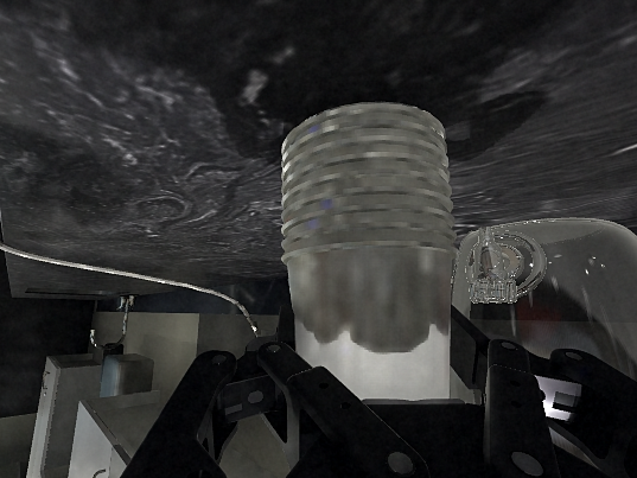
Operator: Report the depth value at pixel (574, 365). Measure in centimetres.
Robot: It's about 11 cm away.
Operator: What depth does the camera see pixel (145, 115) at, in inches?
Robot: Estimated at 6 in.
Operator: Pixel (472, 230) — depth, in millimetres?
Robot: Maybe 387 mm.
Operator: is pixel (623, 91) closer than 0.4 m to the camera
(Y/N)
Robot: Y
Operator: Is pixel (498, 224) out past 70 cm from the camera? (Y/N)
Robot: N
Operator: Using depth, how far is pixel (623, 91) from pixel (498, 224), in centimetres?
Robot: My estimate is 23 cm.
